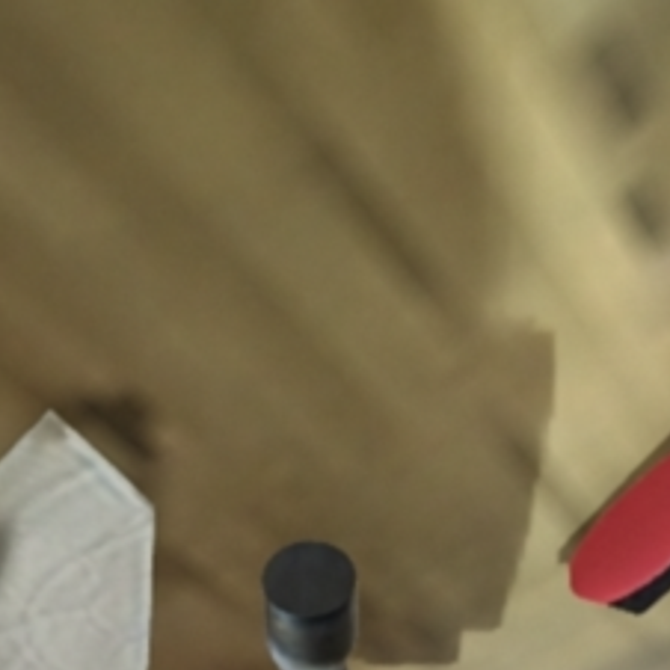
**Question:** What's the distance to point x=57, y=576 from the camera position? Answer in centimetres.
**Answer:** Its depth is about 8.1cm.

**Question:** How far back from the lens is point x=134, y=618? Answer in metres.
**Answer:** Estimated at 0.086m.

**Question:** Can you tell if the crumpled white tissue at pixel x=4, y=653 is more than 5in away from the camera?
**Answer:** no

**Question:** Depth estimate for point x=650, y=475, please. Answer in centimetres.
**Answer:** The camera is 8.5cm from point x=650, y=475.

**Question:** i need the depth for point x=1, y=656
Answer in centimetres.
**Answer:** Approximately 8.0cm.

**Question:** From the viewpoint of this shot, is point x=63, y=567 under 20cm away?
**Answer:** yes

